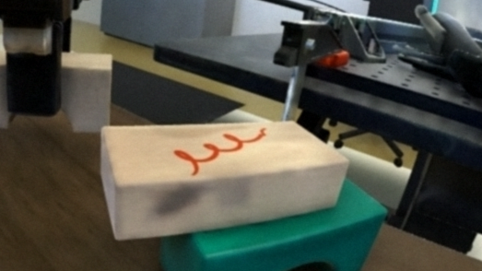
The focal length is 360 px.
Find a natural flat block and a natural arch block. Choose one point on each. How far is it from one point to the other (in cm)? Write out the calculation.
Natural flat block: pixel (197, 176), depth ≈ 7.3 cm
Natural arch block: pixel (80, 75), depth ≈ 14.0 cm
Difference in the image plane ≈ 5.3 cm
Depth difference = 14.0 − 7.3 = 6.7 cm
Distance = √(difference in the image plane² + depth difference²) = √(5.3² + 6.7²) = 8.5 cm
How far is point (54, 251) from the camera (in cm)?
10.1
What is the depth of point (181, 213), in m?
0.074
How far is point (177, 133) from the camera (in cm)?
9.3
